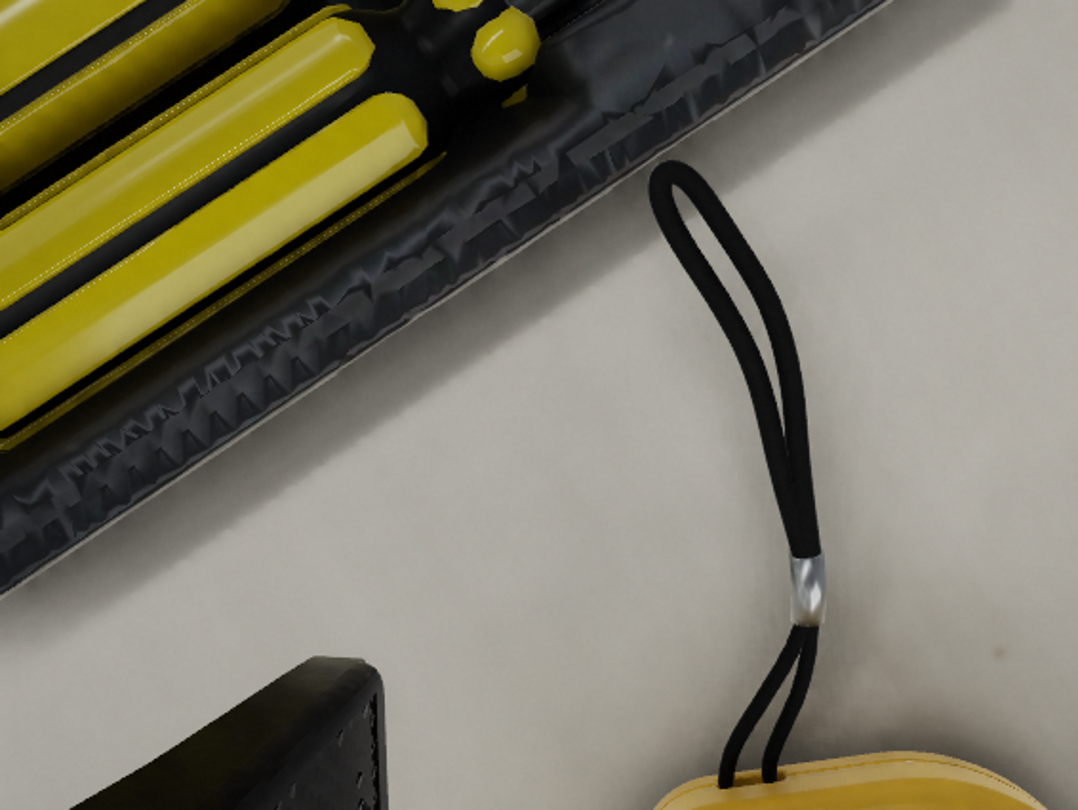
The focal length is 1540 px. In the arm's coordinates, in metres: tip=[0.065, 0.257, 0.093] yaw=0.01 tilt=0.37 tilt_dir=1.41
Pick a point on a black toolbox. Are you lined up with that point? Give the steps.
Black toolbox: at (275, 340)
Spot straight below the gripper: (807, 688)
Offset right in the picture ≈ -0.060 m
Offset up in the picture ≈ 0.036 m
Picture right, in the arm's axes = (cos(yaw), sin(yaw)) = (cos(0.01), sin(0.01)) = (1.000, 0.010)
Picture up, in the arm's axes = (-sin(yaw), cos(yaw)) = (-0.010, 1.000)
Move = offset right × picture right + offset up × picture up = -0.060 × (1.000, 0.010) + 0.036 × (-0.010, 1.000) = (-0.060, 0.035) m
Goal = tip + move = (0.065, 0.257) + (-0.060, 0.035) = (0.005, 0.292) m
Distance to move = √((-0.060)² + 0.035²) = 0.069 m
Lined up (within 0.02 m)? 0.069 ≥ 0.02, so no
